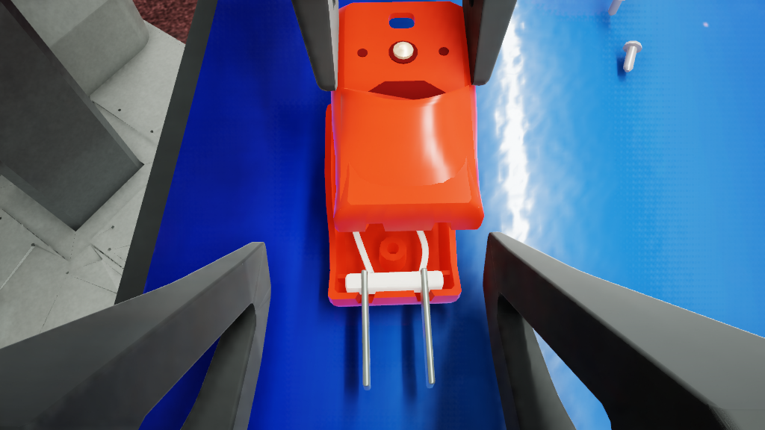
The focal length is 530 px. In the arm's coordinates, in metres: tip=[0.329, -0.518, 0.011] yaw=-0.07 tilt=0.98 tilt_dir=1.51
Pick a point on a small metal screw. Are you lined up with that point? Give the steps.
Small metal screw: at (636, 47)
Where the gripper would land if it went straight down: (376, 271)
Error right in the picture: about 0.074 m
Error up in the picture: about 0.066 m
Picture right, in the arm's axes = (cos(yaw), sin(yaw)) = (cos(-0.07), sin(-0.07)) = (0.998, -0.070)
Picture up, in the arm's axes = (-sin(yaw), cos(yaw)) = (0.070, 0.998)
Move = error right * picture right + error up * picture up = 0.074 * (0.998, -0.070) + 0.066 * (0.070, 0.998) = (0.078, 0.061) m
Goal = tip + move = (0.329, -0.518) + (0.078, 0.061) = (0.407, -0.457) m
Distance to move = sqrt(0.078^2 + 0.061^2) = 0.099 m
Lined up (within 0.02 m)? 0.099 >= 0.02, so no
